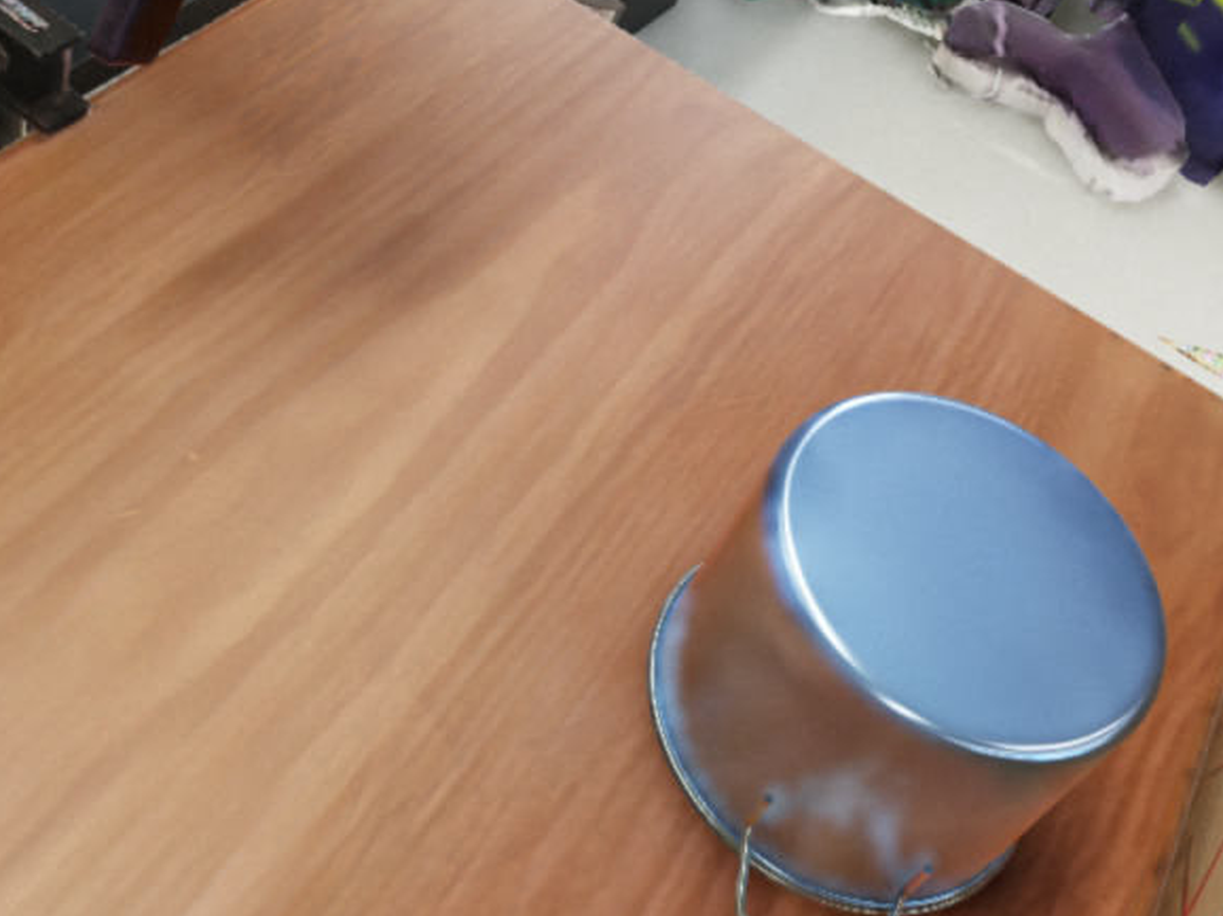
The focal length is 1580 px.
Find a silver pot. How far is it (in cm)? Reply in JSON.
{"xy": [1001, 667], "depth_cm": 30.9}
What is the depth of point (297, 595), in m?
0.361
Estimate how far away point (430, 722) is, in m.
0.348
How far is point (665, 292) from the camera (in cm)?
46.2
